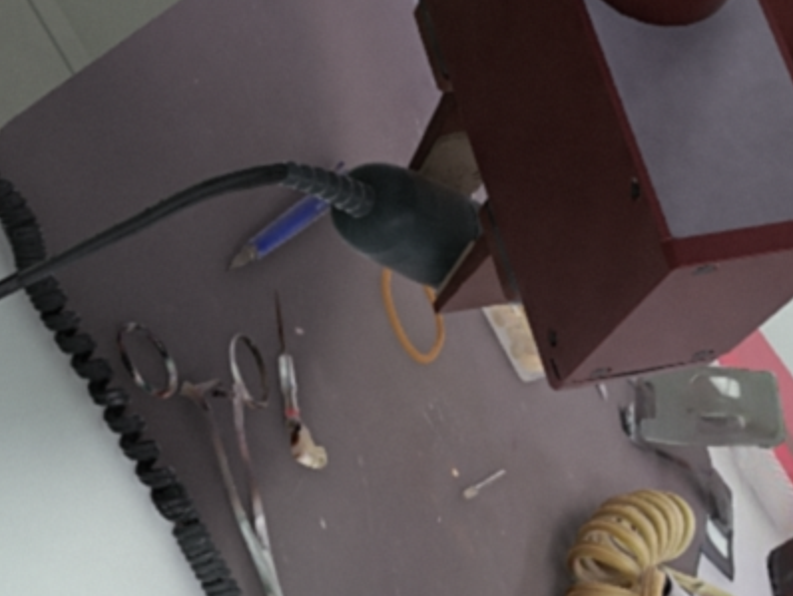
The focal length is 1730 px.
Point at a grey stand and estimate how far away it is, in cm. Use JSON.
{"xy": [740, 411], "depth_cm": 89.9}
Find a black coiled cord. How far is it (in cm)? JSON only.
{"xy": [22, 236], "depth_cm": 51.9}
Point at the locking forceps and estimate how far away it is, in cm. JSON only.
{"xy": [269, 579], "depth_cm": 55.4}
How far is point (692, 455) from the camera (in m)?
0.958
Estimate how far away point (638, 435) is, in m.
0.901
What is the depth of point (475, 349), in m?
0.778
